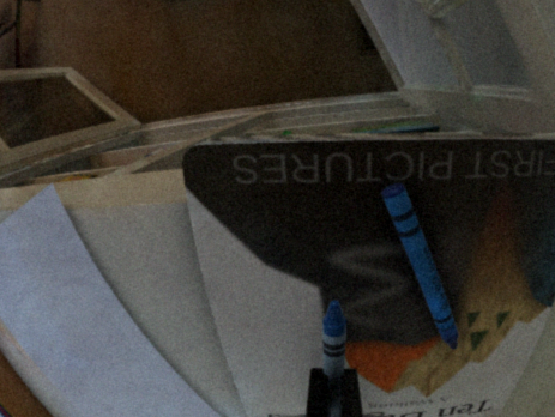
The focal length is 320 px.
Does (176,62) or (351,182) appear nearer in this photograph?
(351,182)

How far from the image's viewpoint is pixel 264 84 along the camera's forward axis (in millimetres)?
1140

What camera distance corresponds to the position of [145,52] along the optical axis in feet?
3.87

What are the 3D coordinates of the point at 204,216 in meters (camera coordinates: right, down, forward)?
(-0.027, 0.003, 0.119)

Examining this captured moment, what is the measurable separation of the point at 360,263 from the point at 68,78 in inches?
57.59

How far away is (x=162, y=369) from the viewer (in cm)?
18.7

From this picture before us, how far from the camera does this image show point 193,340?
0.17 m

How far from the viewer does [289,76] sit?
1.11 metres

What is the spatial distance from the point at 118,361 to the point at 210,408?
7.1cm

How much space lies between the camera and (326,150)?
0.10 meters

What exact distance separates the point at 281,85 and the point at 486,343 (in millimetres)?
1140

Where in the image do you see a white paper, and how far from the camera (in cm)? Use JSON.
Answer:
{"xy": [53, 307], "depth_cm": 19.2}

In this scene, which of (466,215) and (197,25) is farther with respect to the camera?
(197,25)

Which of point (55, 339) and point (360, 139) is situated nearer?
point (360, 139)

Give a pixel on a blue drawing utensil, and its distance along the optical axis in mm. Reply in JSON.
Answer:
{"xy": [441, 307], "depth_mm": 108}

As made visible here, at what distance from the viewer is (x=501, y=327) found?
11.7 centimetres

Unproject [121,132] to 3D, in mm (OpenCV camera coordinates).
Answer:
(-587, -258, 1076)

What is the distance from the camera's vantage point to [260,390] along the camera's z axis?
15.5 centimetres

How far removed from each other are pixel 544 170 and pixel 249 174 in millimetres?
109
